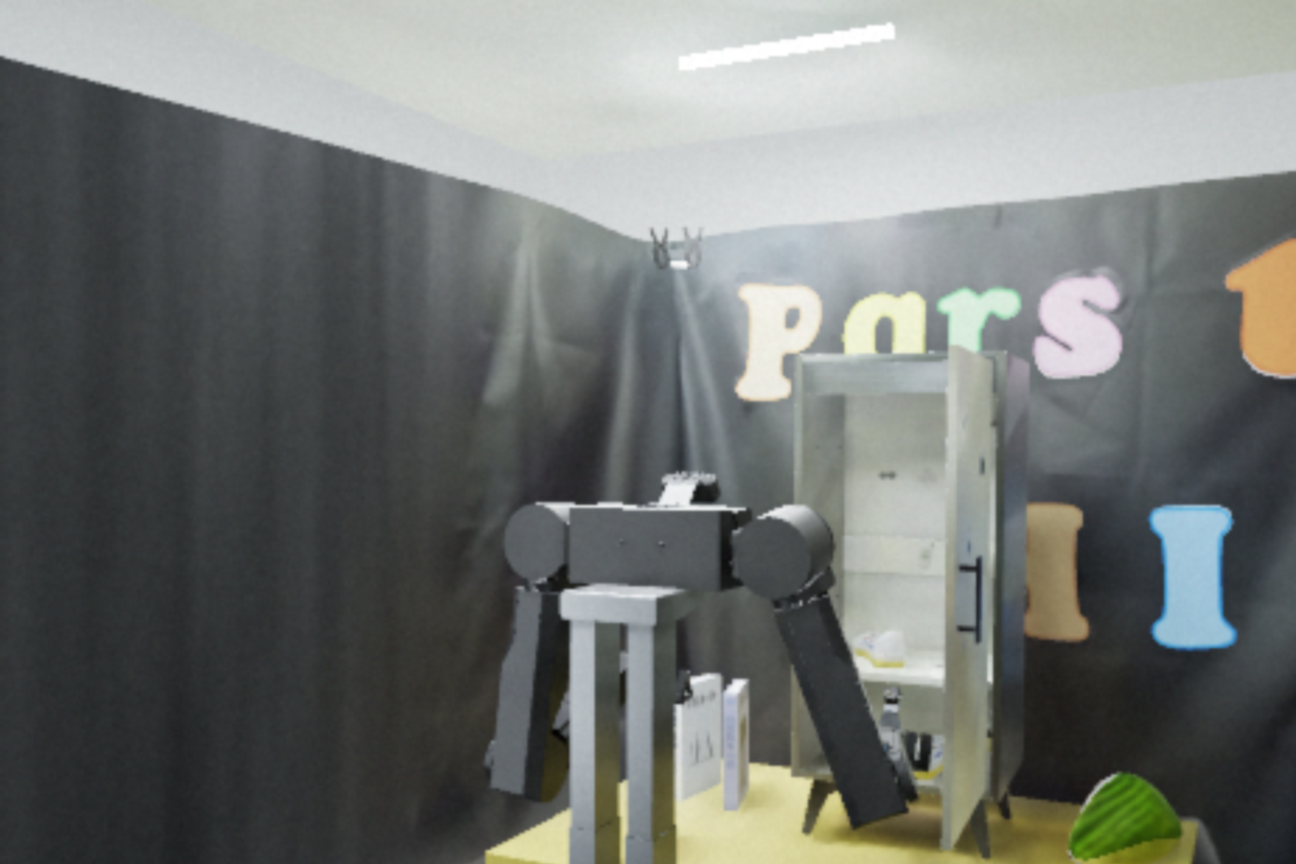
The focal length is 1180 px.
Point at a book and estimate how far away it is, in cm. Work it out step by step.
Pixel: (736, 772)
Edge pixels: (736, 681), (736, 810)
Span in the image = 810 - 681 = 129 px
Actual span ~ 26.7 cm
Depth = focal length * actual span / span in the image = 1180 * 26.7 / 129 = 244.2 cm
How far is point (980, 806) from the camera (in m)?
2.20
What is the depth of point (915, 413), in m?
2.50
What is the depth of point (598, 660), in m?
1.70
